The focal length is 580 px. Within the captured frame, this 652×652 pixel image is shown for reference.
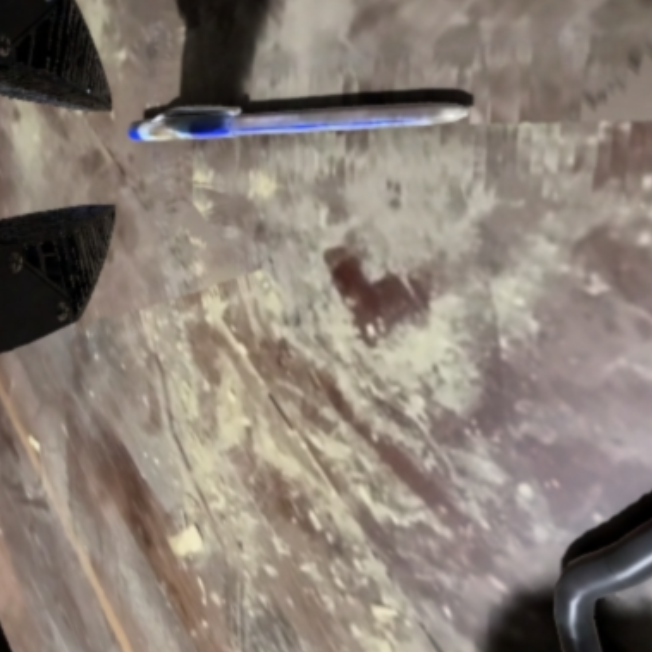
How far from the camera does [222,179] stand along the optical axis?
22.3cm

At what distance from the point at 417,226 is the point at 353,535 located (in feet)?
0.389

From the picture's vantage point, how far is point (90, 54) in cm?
15.2

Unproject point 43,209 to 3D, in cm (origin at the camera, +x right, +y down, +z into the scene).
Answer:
(-15.4, -6.3, 29.9)

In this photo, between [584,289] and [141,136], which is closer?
[584,289]

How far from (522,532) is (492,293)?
73 mm

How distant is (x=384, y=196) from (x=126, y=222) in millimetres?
136

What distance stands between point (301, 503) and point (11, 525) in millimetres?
263

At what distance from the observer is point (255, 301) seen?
229mm

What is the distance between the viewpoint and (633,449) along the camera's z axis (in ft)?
0.547

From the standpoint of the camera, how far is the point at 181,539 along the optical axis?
29.1 cm

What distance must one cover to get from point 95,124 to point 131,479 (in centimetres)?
17.8

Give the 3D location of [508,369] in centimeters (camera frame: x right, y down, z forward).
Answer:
(5.3, 1.1, 18.0)

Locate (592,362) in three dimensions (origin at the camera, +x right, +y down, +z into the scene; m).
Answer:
(0.071, 0.008, 0.166)

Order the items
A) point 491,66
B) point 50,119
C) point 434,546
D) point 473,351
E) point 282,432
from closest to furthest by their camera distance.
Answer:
point 491,66
point 473,351
point 434,546
point 282,432
point 50,119

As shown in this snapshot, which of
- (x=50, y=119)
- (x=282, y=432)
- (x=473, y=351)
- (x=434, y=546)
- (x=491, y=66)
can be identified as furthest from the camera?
(x=50, y=119)

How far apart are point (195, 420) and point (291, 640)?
0.097 metres

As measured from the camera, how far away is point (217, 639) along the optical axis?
291 millimetres

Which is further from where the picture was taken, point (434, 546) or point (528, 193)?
point (434, 546)

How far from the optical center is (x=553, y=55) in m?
0.149

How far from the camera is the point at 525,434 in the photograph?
182mm

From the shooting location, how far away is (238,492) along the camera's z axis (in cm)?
26.0
